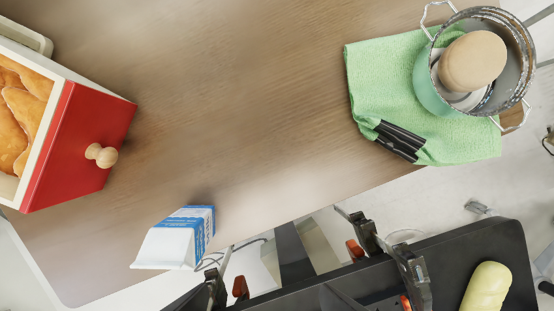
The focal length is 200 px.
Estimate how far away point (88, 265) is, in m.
0.261
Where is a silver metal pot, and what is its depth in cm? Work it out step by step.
Position in the image: (517, 80)
Edge pixels: (468, 117), (484, 5)
Size in the image = √((484 − 468)² + (117 − 5)²) = 113 px
Physical size ≈ 10.2 cm
Distance = focal length × physical size / size in the image = 200 × 10.2 / 113 = 18.1 cm
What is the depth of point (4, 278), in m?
1.048
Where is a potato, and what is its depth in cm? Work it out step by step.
Position in the image: (465, 55)
Edge pixels: (460, 36), (484, 86)
Size in the image = √((484 − 460)² + (86 − 36)²) = 55 px
Physical size ≈ 5.3 cm
Distance = focal length × physical size / size in the image = 200 × 5.3 / 55 = 19.3 cm
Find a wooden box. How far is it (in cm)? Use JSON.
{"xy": [76, 152], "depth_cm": 17.5}
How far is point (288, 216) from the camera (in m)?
0.249
